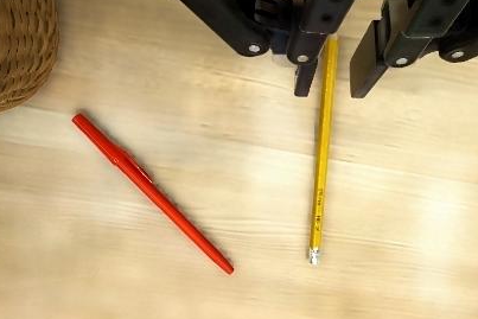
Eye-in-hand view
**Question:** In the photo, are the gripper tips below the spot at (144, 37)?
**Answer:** Yes.

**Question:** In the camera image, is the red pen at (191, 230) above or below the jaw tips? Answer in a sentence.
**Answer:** The red pen at (191, 230) appears below the jaw tips in the camera image.

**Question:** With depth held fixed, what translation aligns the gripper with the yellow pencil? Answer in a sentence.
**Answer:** Aligning the claw with the yellow pencil in the tool frame takes 0.01 metres right and 0.03 metres up.

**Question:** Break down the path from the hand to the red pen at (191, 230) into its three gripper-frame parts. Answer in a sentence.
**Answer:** Expressed in the hand's own frame, the displacement to the red pen at (191, 230) is 0.08 metres left, 0.08 metres down and 0.08 metres forward.

